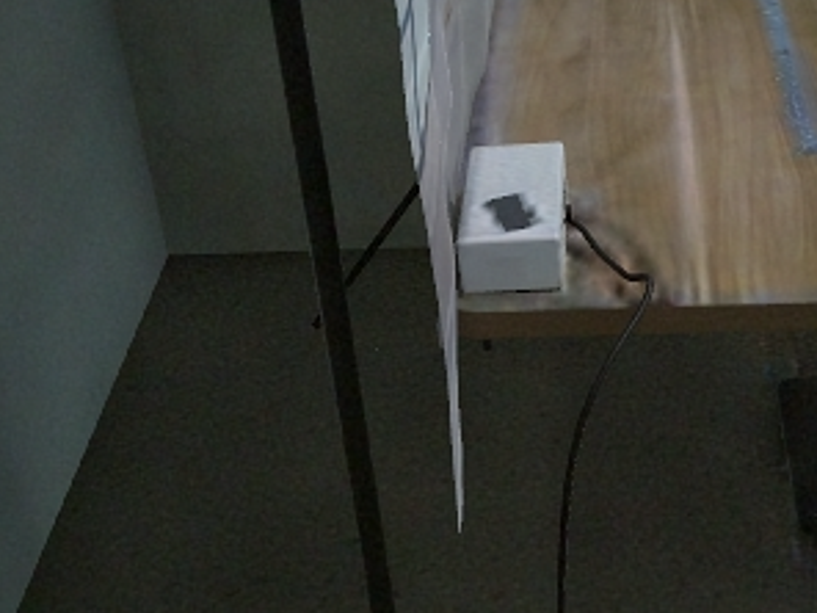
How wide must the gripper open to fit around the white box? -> Around 74 mm.
